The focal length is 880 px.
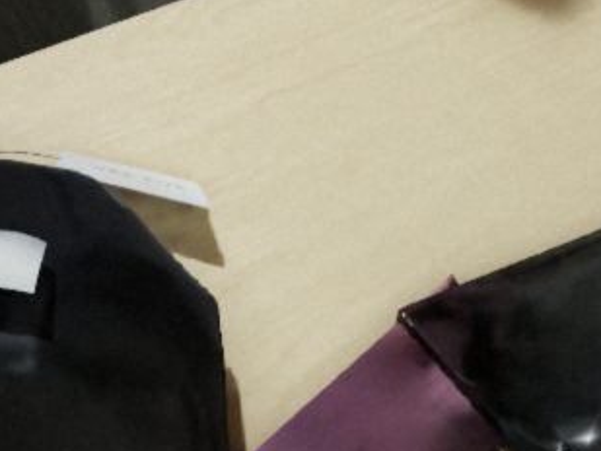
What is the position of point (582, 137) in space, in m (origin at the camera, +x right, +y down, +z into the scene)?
(0.137, -0.043, 0.440)

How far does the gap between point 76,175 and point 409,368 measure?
0.480 feet

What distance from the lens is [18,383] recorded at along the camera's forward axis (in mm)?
264

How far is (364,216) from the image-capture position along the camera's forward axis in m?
0.393

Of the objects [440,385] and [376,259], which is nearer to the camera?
[440,385]

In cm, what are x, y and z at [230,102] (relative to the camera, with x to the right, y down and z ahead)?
(-3.3, -5.9, 41.6)

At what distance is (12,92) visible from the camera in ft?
1.305

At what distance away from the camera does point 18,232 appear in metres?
0.287

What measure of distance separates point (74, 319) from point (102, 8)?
1.287 metres

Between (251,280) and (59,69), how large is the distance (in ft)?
0.465

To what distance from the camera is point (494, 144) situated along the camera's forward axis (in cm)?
42.8

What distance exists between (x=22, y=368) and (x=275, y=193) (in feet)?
0.513

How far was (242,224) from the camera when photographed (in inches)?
14.96

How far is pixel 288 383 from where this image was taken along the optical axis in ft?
1.130

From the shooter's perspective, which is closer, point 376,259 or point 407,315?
point 407,315

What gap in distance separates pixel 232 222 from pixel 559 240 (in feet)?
0.480

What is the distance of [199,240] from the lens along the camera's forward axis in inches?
14.65

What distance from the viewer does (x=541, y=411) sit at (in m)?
0.330

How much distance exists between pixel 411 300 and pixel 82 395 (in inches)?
6.16

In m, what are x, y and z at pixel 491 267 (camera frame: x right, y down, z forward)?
(0.082, 0.018, 0.389)
